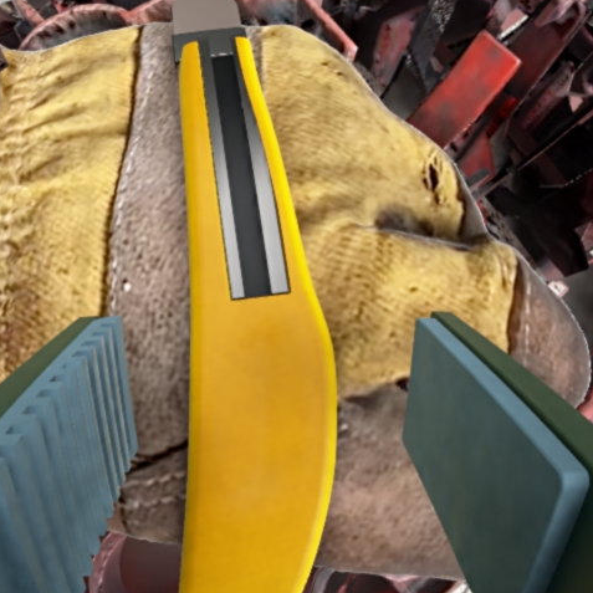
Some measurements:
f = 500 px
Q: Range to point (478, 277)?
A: 0.105 m
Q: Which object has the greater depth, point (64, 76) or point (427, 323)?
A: Point (64, 76)
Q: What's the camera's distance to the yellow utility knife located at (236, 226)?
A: 0.094 m
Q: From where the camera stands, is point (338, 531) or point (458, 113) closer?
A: Point (338, 531)
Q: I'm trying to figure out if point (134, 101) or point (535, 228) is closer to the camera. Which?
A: Point (134, 101)
